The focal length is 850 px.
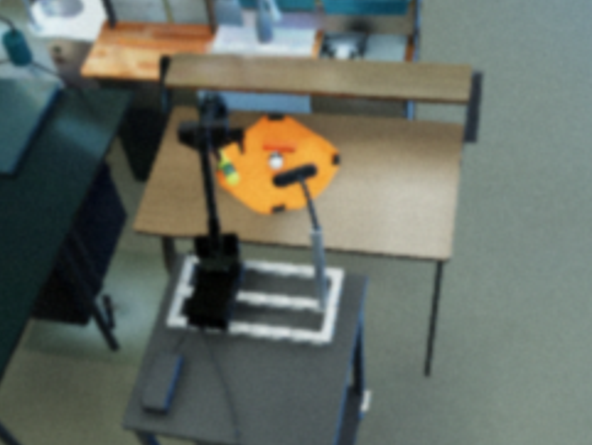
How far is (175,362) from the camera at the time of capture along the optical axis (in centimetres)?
184.8

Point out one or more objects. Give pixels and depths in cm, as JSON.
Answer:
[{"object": "power supply brick", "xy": [153, 399], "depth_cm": 179.8}, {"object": "laptop", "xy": [6, 133], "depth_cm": 246.0}]

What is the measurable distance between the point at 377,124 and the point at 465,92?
250 millimetres

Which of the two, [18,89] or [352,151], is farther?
[18,89]

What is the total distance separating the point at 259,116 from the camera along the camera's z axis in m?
2.337

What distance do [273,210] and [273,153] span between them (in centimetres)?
16.2

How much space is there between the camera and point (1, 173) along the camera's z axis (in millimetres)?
2383

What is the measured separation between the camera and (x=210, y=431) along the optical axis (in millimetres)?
1781

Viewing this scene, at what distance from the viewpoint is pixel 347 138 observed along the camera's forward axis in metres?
2.263

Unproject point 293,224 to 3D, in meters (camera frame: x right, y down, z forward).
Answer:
(-0.006, 0.007, 2.111)

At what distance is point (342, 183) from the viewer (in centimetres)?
217.6

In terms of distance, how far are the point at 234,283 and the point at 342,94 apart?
595 mm

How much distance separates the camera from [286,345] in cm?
189.3

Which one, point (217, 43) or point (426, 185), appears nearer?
point (426, 185)

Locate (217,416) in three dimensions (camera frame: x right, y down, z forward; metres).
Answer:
(-0.170, 0.420, 1.801)

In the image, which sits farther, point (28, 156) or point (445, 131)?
point (28, 156)

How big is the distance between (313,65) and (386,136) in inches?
10.47

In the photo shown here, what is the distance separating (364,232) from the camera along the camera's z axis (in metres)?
2.080
